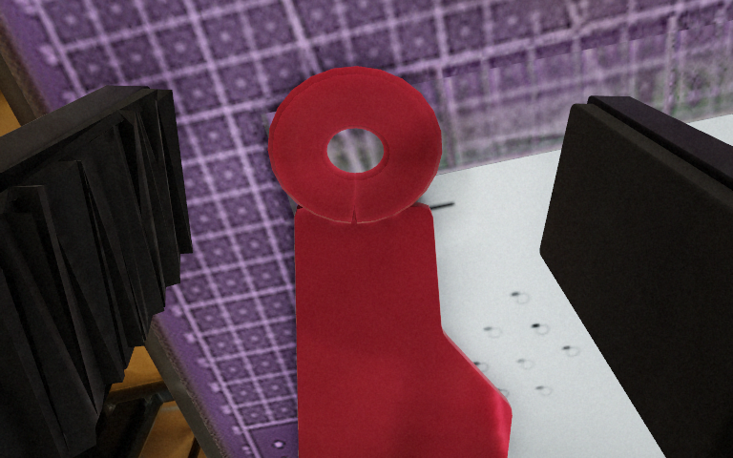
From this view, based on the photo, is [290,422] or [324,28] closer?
[324,28]

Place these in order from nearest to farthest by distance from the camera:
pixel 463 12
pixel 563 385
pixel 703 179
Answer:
pixel 703 179 < pixel 463 12 < pixel 563 385

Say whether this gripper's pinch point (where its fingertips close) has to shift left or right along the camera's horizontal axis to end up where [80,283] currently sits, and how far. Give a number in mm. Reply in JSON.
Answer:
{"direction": "left", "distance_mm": 30}

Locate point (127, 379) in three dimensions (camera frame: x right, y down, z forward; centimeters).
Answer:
(-58.1, 36.5, 122.3)

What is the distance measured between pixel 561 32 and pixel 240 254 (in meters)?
0.093

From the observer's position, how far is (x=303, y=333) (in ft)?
0.455

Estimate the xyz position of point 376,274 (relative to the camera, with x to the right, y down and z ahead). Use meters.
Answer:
(0.003, 0.012, 0.130)

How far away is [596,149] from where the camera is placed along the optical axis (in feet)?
0.226

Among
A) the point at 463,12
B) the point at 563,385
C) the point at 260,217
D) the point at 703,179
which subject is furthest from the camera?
the point at 563,385

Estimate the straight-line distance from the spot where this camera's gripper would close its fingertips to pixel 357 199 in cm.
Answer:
3.4

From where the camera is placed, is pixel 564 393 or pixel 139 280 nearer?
pixel 139 280

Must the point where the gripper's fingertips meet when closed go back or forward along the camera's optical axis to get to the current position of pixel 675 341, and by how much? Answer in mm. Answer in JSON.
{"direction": "back", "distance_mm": 31}

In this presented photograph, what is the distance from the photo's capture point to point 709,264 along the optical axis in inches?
1.84

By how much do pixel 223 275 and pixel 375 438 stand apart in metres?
0.072

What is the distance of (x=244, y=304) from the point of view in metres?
0.141

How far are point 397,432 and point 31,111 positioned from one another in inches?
5.23

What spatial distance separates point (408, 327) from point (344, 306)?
0.019 meters

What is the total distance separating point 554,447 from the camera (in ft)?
0.554

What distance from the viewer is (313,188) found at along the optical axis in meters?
0.115

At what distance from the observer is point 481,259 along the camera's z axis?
133 millimetres

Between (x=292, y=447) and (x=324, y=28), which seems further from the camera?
(x=292, y=447)

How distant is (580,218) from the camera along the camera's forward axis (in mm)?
73

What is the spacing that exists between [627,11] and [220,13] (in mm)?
86

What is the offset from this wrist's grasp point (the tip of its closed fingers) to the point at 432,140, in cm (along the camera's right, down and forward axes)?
(1.4, -1.1, 2.9)

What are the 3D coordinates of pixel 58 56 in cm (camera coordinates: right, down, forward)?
(-6.6, -3.7, 10.8)

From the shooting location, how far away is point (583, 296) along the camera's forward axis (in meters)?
0.072

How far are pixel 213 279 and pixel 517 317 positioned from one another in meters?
0.085
